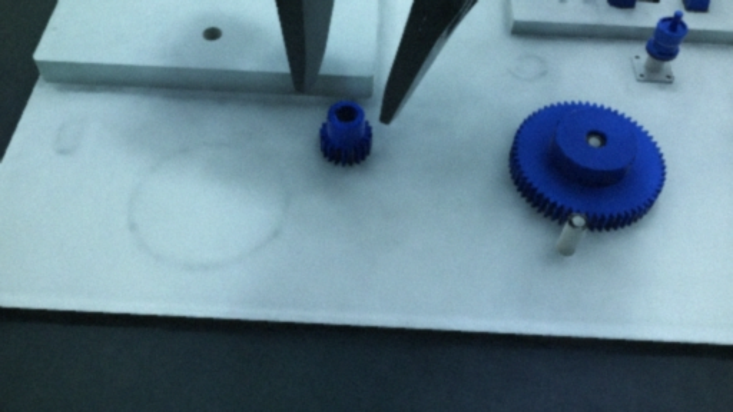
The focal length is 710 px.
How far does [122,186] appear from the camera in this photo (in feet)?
0.947

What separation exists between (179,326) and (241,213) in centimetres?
5.0

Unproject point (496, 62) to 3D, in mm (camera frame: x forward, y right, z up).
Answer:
(337, 61, 68)

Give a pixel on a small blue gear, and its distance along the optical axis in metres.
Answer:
(345, 142), 0.290 metres

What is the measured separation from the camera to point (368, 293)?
10.35 inches

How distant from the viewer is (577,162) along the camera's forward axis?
275 mm

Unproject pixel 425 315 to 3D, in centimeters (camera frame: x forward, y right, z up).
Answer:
(25.8, 2.2, -4.0)

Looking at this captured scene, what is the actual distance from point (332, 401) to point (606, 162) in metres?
0.138

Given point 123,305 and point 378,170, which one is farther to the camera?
point 378,170

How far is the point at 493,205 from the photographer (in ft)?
0.945

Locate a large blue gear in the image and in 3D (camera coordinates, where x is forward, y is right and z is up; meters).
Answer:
(574, 172), at (0.278, 0.082, 0.013)

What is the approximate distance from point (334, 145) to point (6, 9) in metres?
0.196

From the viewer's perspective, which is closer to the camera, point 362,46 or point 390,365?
point 390,365

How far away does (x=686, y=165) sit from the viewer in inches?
11.92

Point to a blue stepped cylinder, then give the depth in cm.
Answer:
(667, 29), 31.5 cm

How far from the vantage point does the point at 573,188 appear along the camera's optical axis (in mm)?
281

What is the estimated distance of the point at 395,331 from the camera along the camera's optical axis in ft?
0.846

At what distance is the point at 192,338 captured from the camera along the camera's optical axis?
0.257 meters

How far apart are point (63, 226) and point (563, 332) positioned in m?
0.193

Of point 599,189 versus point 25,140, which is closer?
point 599,189
